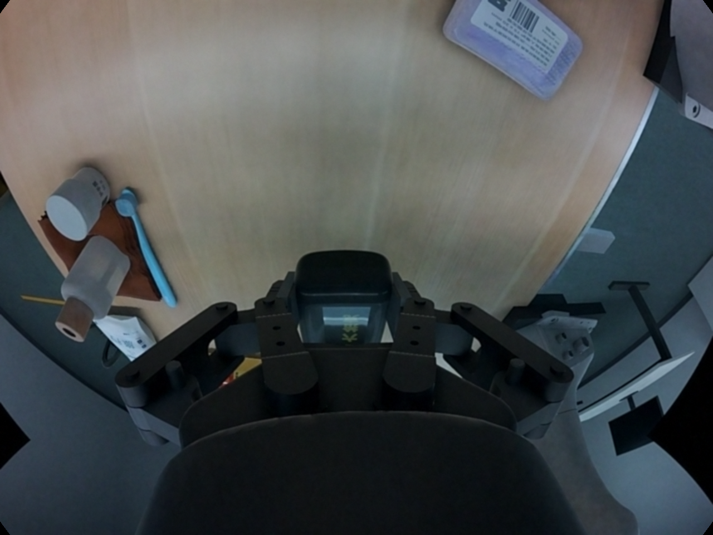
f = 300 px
Pick the nearer of the light purple box at column 513, row 50 and the whitish-grey bottle at column 104, row 280.
Answer: the light purple box
Roughly how much farther back than the surface at column 255, row 525 is the light blue toothbrush at column 123, row 205?
Answer: 19.5 centimetres
Estimate the distance that separates the light blue toothbrush at column 123, row 205 and the whitish-grey bottle at column 104, row 280.
Answer: 8.8 centimetres
Taking the surface at column 195, row 102 as the reference, how far behind it is the surface at column 91, row 264 in depth?
Answer: 5.4 centimetres
What distance is the surface at column 342, row 135 from the camera at?
Answer: 20.4 centimetres
Is the surface at column 133, row 195 set back farther from the camera than the surface at column 572, row 27? Return a boolean.
Answer: true
